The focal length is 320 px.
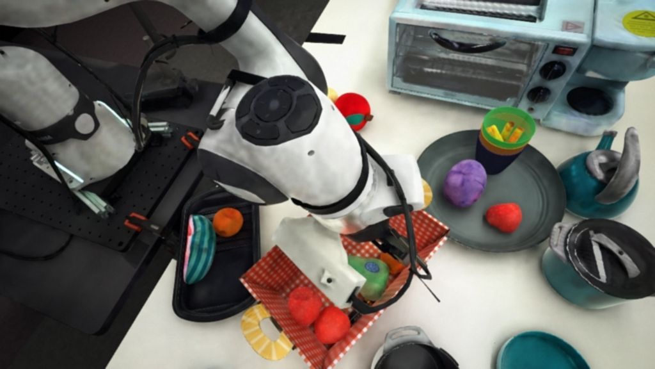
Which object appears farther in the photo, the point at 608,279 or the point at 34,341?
the point at 34,341

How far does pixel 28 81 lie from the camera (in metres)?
0.486

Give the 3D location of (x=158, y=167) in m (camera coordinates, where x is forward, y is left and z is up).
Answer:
(0.690, 0.363, 0.036)

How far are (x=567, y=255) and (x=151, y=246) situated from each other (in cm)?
68.7

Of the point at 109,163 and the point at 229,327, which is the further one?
the point at 109,163

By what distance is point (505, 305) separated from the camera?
49.6cm

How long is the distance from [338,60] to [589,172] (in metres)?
0.603

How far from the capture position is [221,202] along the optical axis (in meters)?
0.659

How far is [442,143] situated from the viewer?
63.9 cm

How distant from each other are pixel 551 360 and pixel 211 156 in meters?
0.526

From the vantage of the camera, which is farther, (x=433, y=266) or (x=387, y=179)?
(x=433, y=266)

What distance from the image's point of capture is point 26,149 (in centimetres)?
75.1

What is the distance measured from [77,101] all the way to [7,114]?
0.095 meters

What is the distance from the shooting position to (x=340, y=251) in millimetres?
358

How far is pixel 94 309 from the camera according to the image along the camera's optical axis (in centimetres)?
55.8

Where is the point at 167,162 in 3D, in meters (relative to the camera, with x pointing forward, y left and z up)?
(0.695, 0.346, 0.048)

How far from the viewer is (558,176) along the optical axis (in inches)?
21.96
